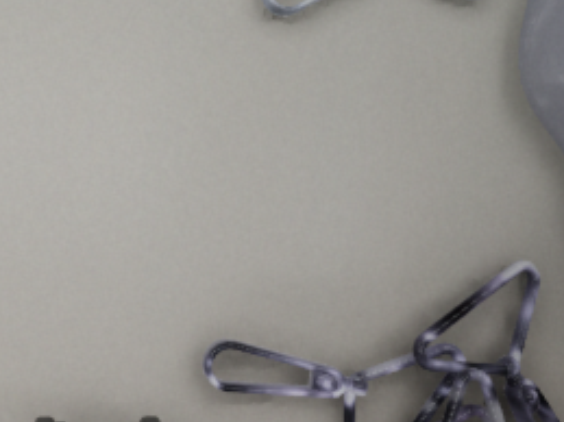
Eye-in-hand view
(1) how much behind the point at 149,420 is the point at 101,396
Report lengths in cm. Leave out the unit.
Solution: 3.8
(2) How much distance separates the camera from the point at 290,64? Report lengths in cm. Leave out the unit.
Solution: 19.2
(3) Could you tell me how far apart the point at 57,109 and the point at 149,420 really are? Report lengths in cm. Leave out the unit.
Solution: 8.5
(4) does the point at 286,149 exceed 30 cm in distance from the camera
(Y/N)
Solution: N
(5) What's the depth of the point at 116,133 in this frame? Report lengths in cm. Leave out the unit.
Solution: 17.3
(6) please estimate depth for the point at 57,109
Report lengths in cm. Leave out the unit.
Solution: 16.7
